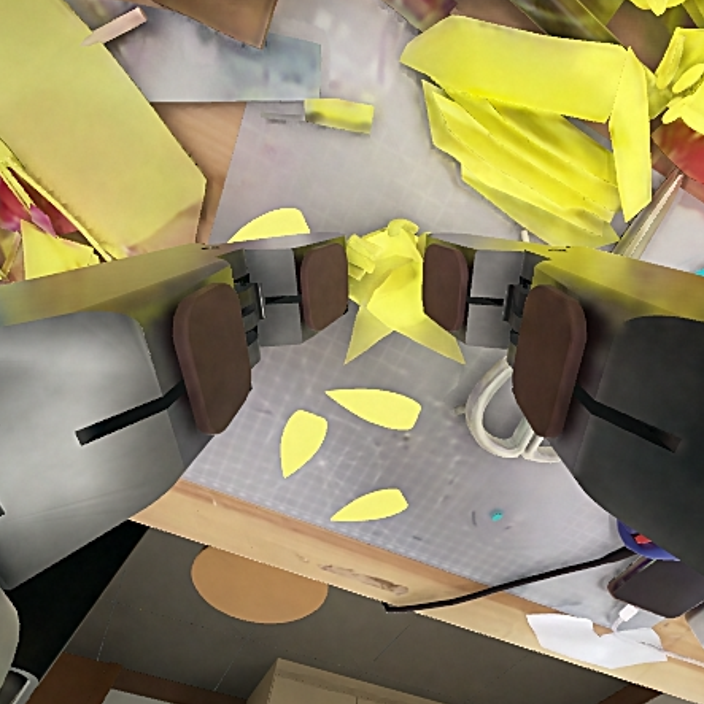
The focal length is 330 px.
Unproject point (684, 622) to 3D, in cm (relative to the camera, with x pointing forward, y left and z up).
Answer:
(27.8, -30.2, -23.8)

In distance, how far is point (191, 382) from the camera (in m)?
0.063

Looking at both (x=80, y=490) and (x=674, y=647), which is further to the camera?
(x=674, y=647)

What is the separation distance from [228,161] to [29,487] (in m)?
0.152

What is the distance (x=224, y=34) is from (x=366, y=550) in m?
0.327

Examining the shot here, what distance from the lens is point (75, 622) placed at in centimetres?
35.9

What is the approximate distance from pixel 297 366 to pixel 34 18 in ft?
0.568

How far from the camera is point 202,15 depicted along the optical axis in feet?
0.400

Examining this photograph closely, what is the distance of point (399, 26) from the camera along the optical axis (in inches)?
4.73

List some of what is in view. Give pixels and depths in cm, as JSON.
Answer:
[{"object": "white scissors", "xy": [487, 385], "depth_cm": 17.0}, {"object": "yellow foam petal", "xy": [382, 407], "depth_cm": 20.6}, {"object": "small yellow foam flower", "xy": [396, 286], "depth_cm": 13.3}, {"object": "white paper", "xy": [572, 633], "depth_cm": 29.0}, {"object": "light yellow foam sheet", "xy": [105, 167], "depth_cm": 15.3}, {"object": "grey-blue flat strip", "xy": [156, 45], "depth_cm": 13.2}]

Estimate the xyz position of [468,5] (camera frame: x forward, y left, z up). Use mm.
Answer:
(114, -48, 140)

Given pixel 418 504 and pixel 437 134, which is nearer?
pixel 437 134

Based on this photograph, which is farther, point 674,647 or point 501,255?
point 674,647

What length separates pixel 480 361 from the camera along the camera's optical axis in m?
0.185

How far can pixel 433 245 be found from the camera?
11.7 cm

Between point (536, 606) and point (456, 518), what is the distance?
136 millimetres

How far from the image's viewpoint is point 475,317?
0.340ft

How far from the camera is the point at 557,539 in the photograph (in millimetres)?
245
